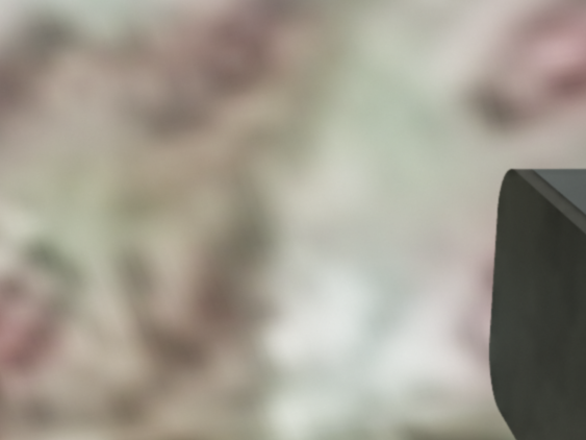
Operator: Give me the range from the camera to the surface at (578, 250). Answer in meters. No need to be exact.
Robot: 0.09 meters.
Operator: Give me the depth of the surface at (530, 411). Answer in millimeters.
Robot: 105 millimeters.
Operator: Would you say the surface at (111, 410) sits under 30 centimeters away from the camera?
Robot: Yes.
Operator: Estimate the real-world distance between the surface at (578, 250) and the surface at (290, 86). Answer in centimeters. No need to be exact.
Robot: 6 centimeters.
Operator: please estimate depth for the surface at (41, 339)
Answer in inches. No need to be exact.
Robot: 6 inches.
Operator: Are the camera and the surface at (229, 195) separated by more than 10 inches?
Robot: No.
